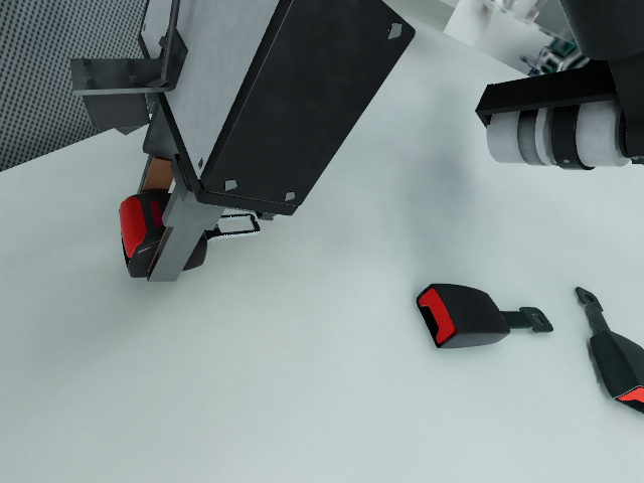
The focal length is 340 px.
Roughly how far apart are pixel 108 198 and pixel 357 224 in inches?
9.04

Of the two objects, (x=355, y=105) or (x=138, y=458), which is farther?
(x=138, y=458)

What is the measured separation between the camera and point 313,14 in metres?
0.09

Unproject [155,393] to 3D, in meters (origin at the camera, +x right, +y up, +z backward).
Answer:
(-0.094, -0.086, -0.196)

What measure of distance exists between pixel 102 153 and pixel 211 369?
0.744ft

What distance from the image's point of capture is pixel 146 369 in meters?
0.20

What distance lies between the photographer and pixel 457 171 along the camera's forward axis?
1.816 feet

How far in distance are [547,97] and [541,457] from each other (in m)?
0.29

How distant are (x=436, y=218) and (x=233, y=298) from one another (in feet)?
0.92

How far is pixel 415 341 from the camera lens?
28.6 cm

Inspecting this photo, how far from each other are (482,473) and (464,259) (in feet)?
0.72

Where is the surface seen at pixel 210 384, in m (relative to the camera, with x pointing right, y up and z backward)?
(-0.067, -0.087, -0.209)

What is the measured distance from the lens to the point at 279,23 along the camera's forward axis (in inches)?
3.58

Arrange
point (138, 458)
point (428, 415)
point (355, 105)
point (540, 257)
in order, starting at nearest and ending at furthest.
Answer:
1. point (355, 105)
2. point (138, 458)
3. point (428, 415)
4. point (540, 257)

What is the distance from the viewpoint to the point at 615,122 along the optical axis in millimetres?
290

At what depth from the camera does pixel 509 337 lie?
1.077 ft

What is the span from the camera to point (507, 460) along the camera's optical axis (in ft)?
0.79

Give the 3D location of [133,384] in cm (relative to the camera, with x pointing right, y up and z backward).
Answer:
(-10.7, -8.1, -19.5)

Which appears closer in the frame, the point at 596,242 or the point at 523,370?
the point at 523,370

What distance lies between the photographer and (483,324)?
0.28m

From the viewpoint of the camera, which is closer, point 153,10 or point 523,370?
point 153,10

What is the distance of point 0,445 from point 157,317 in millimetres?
90

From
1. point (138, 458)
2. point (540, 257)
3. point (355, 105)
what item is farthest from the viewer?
point (540, 257)
